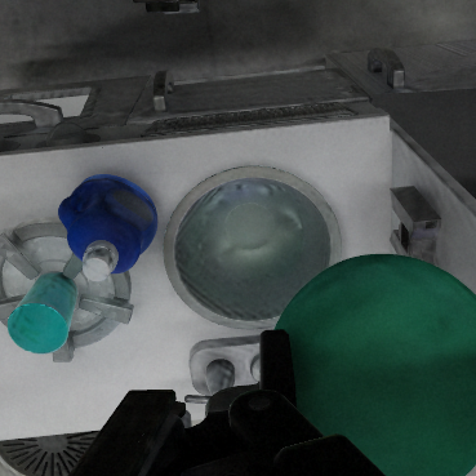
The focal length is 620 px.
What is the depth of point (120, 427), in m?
0.107
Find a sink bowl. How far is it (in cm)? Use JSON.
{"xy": [238, 230], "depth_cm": 63.1}
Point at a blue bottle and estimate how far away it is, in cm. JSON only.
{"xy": [118, 213], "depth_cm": 47.1}
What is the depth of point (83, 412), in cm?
64.9
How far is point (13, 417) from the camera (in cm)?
64.7
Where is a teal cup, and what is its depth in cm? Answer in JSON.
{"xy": [26, 325], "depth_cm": 53.5}
